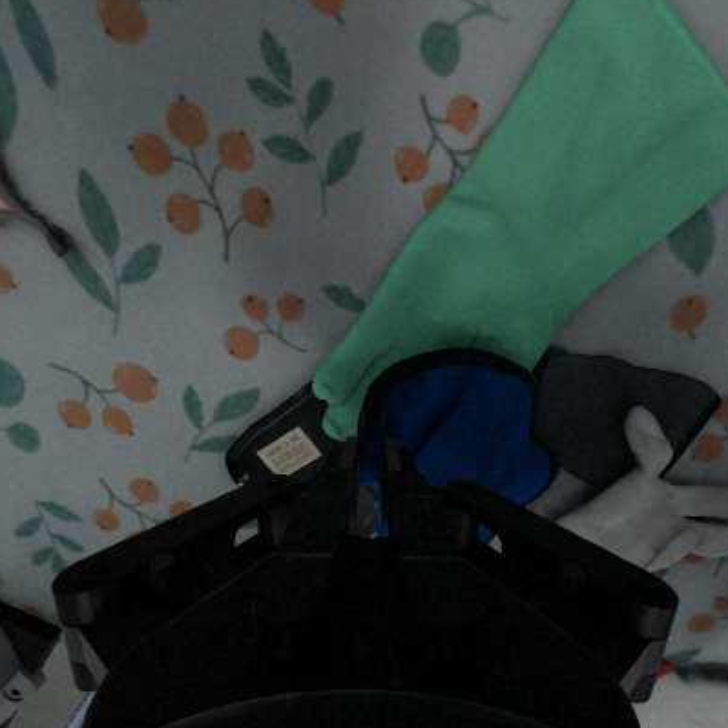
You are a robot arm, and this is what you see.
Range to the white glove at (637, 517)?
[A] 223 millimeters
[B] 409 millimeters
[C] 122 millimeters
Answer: A
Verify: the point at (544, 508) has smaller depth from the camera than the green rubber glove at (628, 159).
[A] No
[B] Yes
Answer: A
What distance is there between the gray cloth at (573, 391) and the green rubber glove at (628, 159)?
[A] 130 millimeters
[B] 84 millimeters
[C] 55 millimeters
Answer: A
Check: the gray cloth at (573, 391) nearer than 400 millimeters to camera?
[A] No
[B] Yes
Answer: B
